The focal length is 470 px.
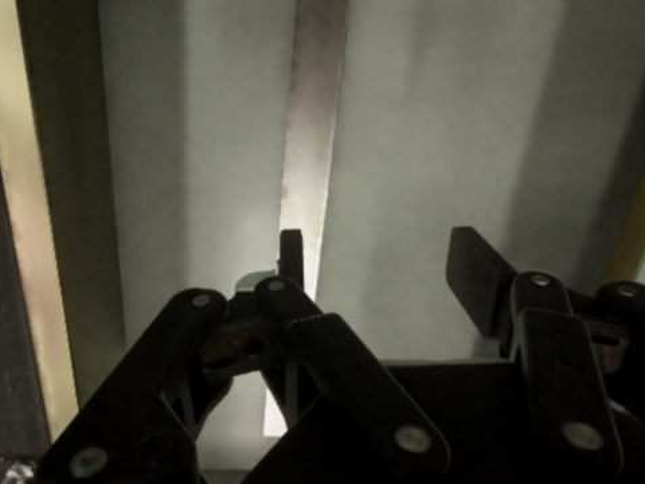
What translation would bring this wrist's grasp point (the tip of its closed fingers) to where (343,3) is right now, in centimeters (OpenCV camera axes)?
(-0.8, -11.4, 4.9)

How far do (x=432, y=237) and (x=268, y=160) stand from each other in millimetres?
106

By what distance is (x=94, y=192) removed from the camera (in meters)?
0.217

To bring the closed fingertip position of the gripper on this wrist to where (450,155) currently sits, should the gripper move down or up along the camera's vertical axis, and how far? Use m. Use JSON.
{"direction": "up", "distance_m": 0.049}

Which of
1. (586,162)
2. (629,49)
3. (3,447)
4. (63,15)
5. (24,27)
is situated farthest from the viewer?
(3,447)

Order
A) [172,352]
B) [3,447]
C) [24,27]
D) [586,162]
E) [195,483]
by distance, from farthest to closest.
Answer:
[3,447] > [586,162] > [24,27] > [172,352] > [195,483]

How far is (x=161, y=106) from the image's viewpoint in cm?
23.1

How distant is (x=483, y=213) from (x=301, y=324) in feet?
0.681

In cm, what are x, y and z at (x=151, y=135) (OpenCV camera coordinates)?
(-8.9, -5.5, 23.6)

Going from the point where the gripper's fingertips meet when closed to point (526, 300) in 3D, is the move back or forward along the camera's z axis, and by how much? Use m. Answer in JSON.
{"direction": "back", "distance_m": 0.056}

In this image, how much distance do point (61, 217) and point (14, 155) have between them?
2.9 cm

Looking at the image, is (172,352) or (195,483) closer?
(195,483)

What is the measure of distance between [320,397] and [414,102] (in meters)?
0.192

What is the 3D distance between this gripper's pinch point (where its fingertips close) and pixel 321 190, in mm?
94

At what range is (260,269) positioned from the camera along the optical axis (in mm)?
276

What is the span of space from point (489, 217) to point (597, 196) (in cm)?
6.2

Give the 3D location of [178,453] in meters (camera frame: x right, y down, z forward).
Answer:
(-0.022, 0.033, 0.071)

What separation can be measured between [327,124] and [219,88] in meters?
0.057

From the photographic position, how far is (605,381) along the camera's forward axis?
0.123 meters

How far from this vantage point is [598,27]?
0.240 metres

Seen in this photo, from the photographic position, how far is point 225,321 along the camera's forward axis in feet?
0.369

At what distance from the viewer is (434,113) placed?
24.9cm

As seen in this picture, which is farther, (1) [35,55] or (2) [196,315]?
(1) [35,55]

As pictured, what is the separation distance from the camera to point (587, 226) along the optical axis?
287mm

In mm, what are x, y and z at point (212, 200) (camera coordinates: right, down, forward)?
(-61, -23, 255)

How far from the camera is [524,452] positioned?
3.02 inches
